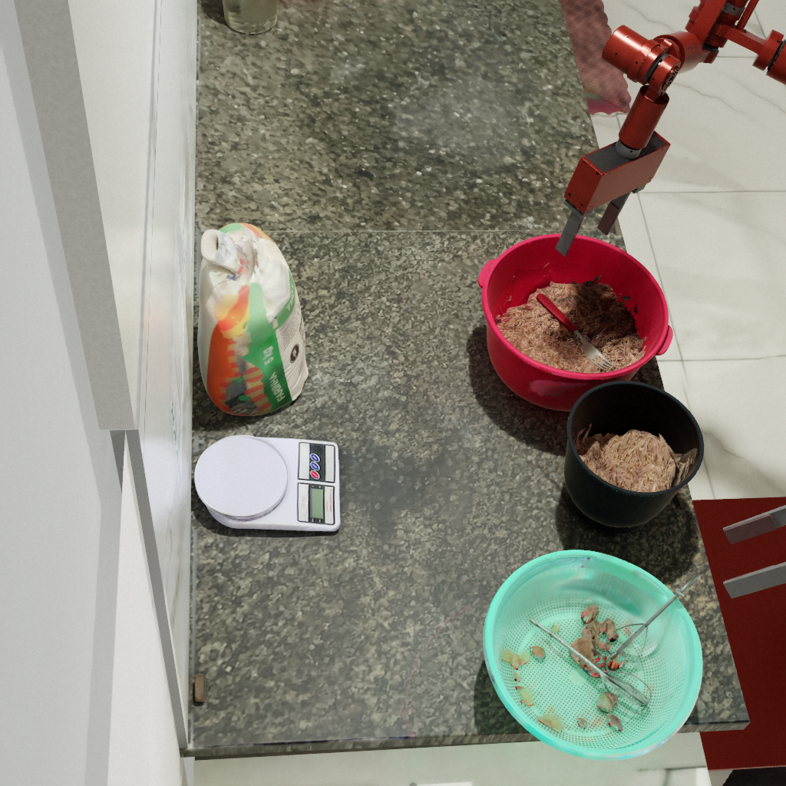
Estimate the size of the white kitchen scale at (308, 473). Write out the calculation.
Physical size ≈ 21.8 cm
Opposite edges: (194, 480), (339, 485)
Size in pixels = √((339 − 194)² + (485 − 480)²) = 145 px
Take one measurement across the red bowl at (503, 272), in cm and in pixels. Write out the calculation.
Physical size ≈ 29.6 cm
Opposite edges: (489, 355), (649, 272)
Size in pixels = √((649 − 489)² + (355 − 272)²) = 180 px
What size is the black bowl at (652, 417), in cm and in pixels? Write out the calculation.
Physical size ≈ 23.0 cm
Opposite edges: (570, 507), (674, 397)
Size in pixels = √((674 − 570)² + (507 − 397)²) = 151 px
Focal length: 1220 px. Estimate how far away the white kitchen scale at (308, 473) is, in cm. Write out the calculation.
Distance from the camera = focal length × physical size ÷ size in pixels = 1220 × 21.8 ÷ 145 = 183.4 cm
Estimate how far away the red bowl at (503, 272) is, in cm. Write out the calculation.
Distance from the camera = focal length × physical size ÷ size in pixels = 1220 × 29.6 ÷ 180 = 200.6 cm
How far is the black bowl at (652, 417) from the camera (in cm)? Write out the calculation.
Distance from the camera = focal length × physical size ÷ size in pixels = 1220 × 23.0 ÷ 151 = 185.8 cm
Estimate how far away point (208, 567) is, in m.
1.767
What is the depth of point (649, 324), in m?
1.971
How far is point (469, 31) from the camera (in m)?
2.546
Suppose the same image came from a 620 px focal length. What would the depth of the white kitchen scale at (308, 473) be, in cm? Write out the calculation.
Distance from the camera = focal length × physical size ÷ size in pixels = 620 × 21.8 ÷ 145 = 93.2 cm
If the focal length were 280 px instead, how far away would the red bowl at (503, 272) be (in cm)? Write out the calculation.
Distance from the camera = focal length × physical size ÷ size in pixels = 280 × 29.6 ÷ 180 = 46.0 cm
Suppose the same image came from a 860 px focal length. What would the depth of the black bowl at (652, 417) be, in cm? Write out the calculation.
Distance from the camera = focal length × physical size ÷ size in pixels = 860 × 23.0 ÷ 151 = 131.0 cm
